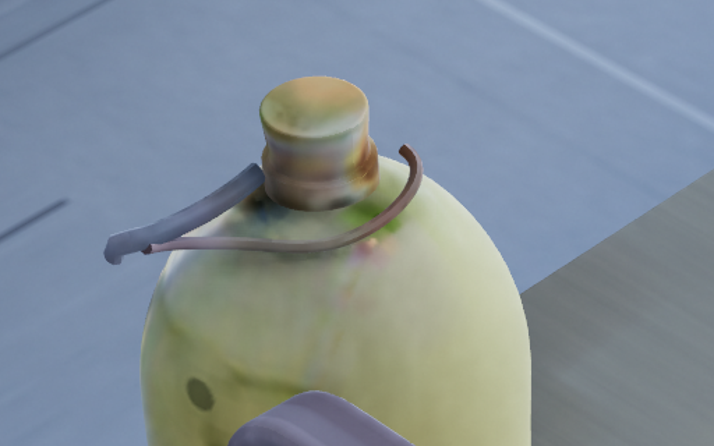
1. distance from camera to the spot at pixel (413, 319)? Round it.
Looks like 108 centimeters.
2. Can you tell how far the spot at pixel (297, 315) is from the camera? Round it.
Roughly 108 centimeters.
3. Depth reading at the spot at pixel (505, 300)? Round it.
Roughly 111 centimeters from the viewpoint.
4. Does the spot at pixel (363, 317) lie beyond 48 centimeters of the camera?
yes
